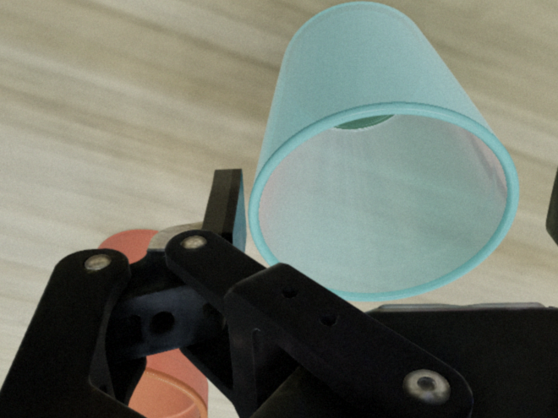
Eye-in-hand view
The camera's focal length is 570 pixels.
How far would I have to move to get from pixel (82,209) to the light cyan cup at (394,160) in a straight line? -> 150 mm.
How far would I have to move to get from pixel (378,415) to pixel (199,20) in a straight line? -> 171 mm.
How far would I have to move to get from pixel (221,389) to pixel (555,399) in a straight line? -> 61 mm.
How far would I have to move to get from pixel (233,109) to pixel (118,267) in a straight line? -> 137 mm.
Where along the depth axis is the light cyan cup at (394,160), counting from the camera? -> 219 mm.
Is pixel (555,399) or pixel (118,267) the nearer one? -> Pixel (555,399).
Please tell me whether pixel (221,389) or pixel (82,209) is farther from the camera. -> Pixel (82,209).
